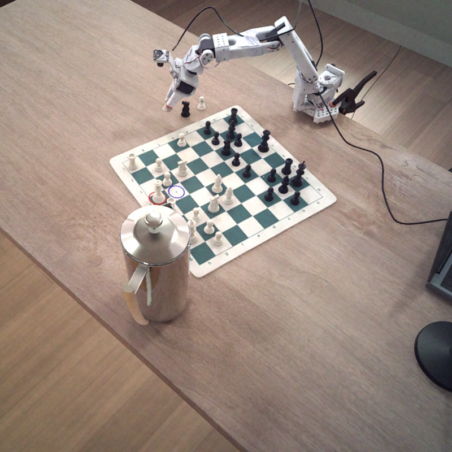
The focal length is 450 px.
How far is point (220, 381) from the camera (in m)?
0.724
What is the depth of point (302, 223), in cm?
90.4
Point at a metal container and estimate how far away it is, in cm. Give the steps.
Pixel: (145, 299)
Edges: (127, 274), (189, 270)
Span in the image = √((189 - 127)² + (274 - 270)²) = 62 px
Actual span ≈ 9.6 cm
Distance = focal length · actual span / span in the image = 450 · 9.6 / 62 = 69.7 cm
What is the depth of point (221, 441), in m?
1.351
